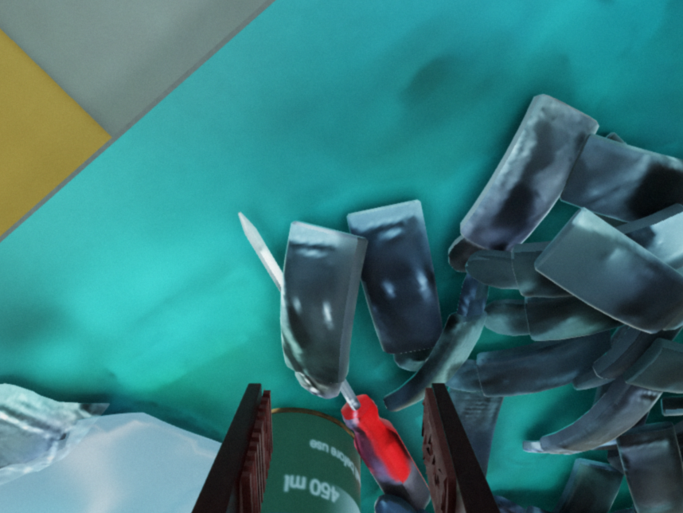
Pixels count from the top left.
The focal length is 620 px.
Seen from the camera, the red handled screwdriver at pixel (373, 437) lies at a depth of 279mm.
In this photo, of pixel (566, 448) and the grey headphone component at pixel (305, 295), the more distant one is pixel (566, 448).
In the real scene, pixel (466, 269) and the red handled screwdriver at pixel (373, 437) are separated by 94mm, point to point.
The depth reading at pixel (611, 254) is 198mm.
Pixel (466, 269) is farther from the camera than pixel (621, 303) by 32mm.
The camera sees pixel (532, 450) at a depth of 287mm.
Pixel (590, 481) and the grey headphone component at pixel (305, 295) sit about 182mm from each other.
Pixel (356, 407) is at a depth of 277mm.
